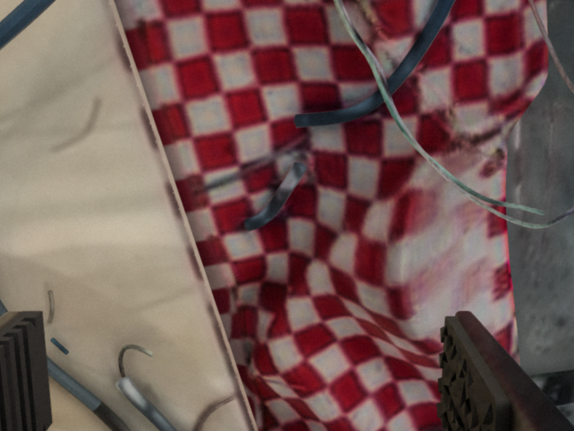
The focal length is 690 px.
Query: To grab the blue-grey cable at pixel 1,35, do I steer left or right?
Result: left
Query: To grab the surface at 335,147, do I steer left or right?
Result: right
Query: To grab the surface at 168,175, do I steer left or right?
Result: left
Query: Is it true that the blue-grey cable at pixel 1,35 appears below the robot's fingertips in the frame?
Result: no
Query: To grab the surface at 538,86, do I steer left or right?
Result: right
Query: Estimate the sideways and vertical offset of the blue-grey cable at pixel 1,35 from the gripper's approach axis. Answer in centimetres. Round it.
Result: 6 cm to the left / 7 cm up
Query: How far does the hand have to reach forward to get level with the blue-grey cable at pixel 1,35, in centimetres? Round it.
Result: 4 cm
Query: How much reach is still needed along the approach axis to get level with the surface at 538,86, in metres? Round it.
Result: 0.12 m
